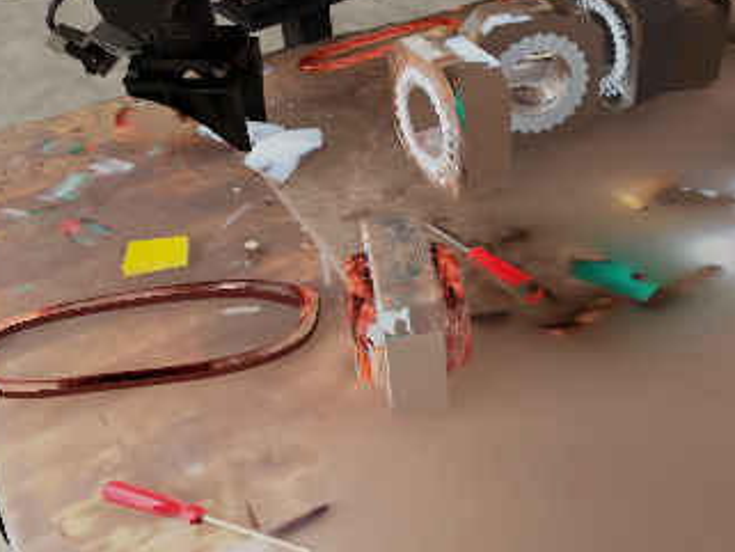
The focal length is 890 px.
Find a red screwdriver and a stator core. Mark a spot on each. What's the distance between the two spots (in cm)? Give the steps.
Red screwdriver: at (495, 273), depth: about 75.6 cm
Stator core: at (433, 74), depth: about 79.9 cm
Gap in the image plane: about 18.7 cm
Depth gap = 79.9 - 75.6 = 4.3 cm
Total distance = sqrt(gap in the image plane^2 + depth gap^2) = sqrt(18.7^2 + 4.3^2) = 19.2 cm
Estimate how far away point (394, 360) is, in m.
0.593
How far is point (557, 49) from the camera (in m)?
0.879
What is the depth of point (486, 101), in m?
0.784
